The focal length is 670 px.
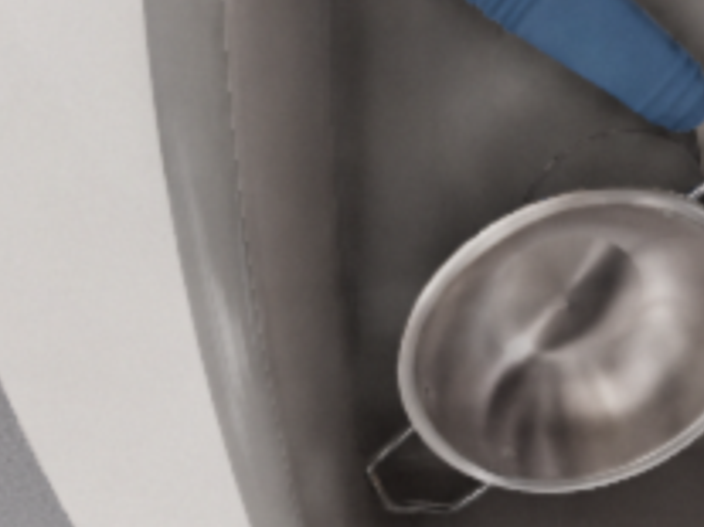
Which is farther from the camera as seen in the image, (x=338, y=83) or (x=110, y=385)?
(x=338, y=83)

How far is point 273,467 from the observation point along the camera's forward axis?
0.123 meters

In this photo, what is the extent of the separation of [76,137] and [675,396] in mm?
172

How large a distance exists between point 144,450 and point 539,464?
115mm

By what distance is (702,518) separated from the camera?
7.50 inches

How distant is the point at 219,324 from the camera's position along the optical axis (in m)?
0.106

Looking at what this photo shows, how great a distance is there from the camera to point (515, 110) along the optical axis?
0.514 feet

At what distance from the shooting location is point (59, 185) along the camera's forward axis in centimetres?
10.1

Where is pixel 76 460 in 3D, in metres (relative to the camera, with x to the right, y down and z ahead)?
(-0.061, 0.041, 0.132)

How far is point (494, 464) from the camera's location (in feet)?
0.593

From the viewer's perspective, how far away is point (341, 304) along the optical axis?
0.604 ft

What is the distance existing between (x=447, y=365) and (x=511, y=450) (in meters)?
0.033

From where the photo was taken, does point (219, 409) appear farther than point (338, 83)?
No

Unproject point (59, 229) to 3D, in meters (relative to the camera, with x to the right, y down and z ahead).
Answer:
(-0.049, -0.006, 0.105)

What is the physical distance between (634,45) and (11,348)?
0.141 meters

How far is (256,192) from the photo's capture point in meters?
0.101
